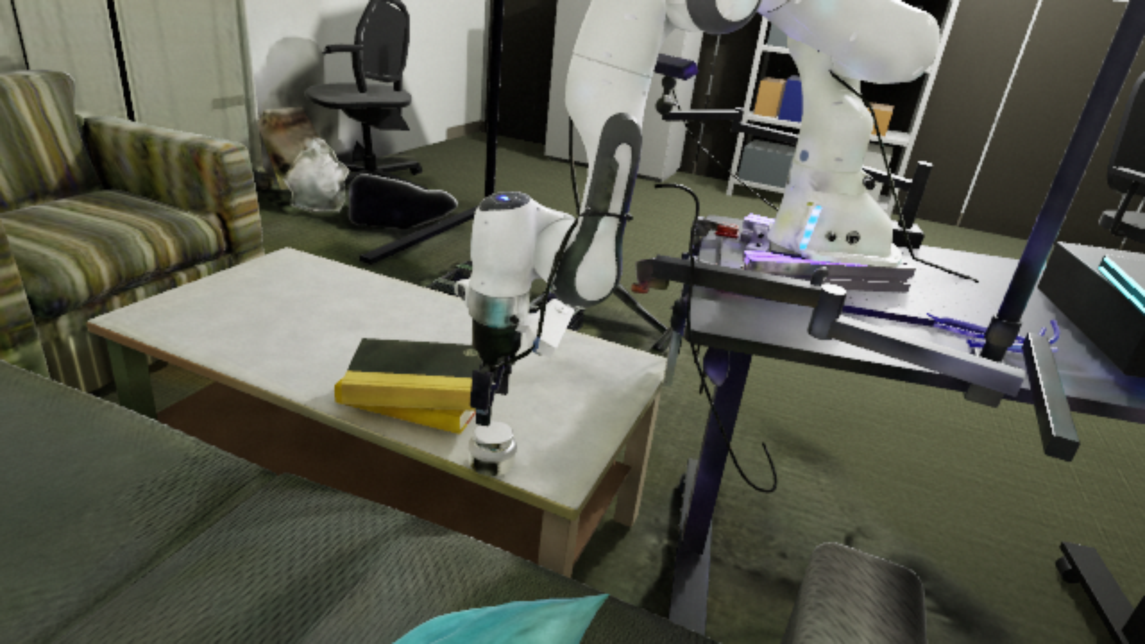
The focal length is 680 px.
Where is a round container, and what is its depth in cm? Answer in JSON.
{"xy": [500, 458], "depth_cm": 107.8}
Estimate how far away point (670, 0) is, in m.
0.867
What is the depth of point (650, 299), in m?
2.908
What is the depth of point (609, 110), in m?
0.860
